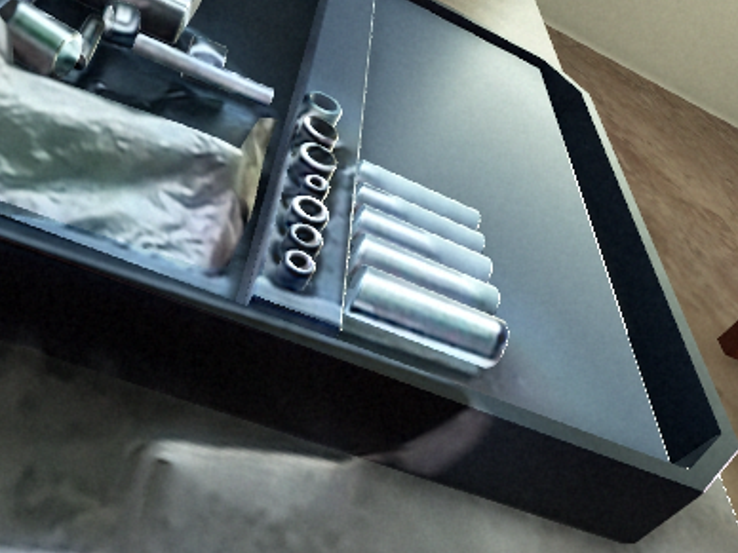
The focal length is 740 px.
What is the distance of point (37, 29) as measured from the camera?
1.095 feet

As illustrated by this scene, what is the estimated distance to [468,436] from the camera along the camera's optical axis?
0.924ft

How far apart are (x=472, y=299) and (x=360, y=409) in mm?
69

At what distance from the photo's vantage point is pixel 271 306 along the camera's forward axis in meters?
0.257

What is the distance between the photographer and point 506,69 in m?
0.597

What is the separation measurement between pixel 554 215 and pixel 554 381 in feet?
0.487

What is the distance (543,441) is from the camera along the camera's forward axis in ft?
0.926

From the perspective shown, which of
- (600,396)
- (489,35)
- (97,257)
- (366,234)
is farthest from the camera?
(489,35)

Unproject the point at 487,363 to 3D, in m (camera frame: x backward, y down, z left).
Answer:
(-0.294, 0.035, -0.048)

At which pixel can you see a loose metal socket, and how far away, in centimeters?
(122,19), 39.0 centimeters

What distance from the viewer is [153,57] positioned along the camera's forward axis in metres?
0.374

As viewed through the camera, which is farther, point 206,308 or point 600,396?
point 600,396

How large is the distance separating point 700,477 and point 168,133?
0.268 metres

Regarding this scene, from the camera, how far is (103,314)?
0.815 feet

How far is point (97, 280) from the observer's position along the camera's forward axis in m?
0.239

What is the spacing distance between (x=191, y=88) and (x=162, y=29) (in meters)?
0.046

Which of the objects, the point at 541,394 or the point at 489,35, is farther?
the point at 489,35

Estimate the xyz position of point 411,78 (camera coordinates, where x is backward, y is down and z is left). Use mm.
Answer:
(-492, -132, -29)
